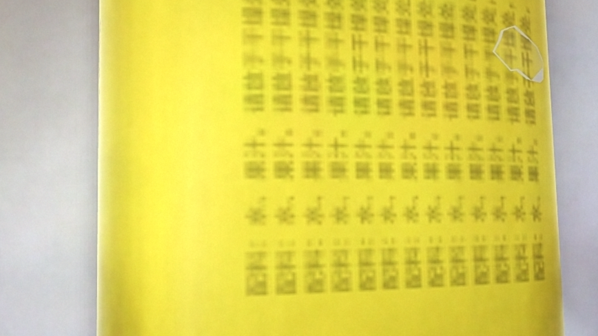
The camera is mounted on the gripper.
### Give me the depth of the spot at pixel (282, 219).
5.7 centimetres

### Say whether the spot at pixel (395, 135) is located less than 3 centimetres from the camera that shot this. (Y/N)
N

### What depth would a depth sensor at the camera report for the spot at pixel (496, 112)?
6.6 centimetres

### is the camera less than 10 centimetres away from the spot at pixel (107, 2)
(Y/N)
Y

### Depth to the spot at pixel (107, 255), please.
6.4 centimetres

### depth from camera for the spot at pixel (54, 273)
10.3 centimetres

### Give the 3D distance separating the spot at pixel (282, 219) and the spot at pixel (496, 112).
2.7 centimetres

